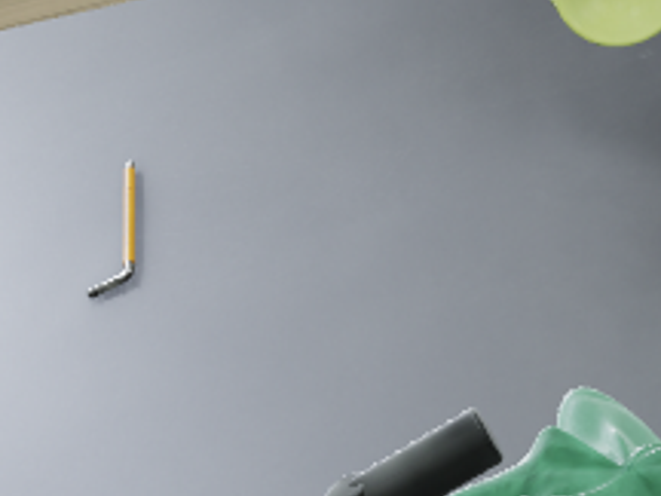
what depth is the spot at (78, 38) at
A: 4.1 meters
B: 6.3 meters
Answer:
A: 4.1 meters
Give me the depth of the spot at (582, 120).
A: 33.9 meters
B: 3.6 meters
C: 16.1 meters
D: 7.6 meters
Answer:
B: 3.6 meters
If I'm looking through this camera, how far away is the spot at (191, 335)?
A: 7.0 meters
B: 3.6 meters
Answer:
B: 3.6 meters
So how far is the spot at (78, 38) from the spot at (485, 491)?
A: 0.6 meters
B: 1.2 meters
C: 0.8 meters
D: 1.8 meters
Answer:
B: 1.2 meters
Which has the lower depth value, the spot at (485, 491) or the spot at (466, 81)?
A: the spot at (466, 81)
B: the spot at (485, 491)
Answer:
B: the spot at (485, 491)
